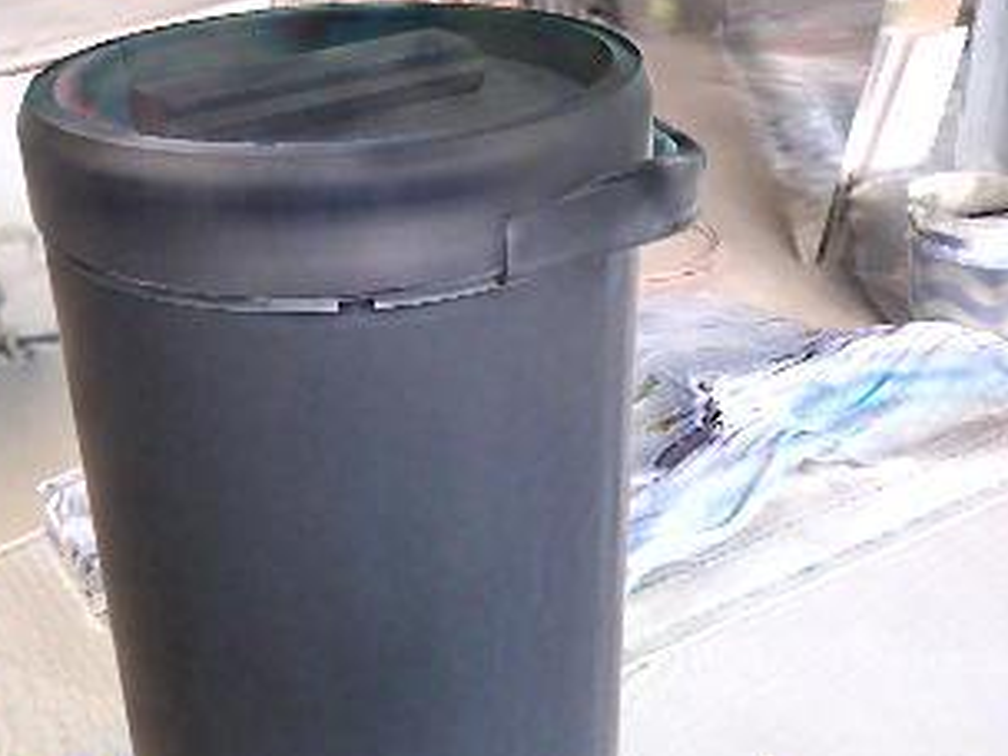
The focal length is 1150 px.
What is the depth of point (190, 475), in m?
0.157
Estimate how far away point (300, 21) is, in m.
0.216
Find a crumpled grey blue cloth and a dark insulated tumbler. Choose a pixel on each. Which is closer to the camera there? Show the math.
Crumpled grey blue cloth: at (777, 392), depth ~ 59.4 cm
Dark insulated tumbler: at (389, 678), depth ~ 16.4 cm
Depths: 16.4 < 59.4
Closer to the camera: dark insulated tumbler
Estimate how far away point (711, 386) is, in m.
0.599
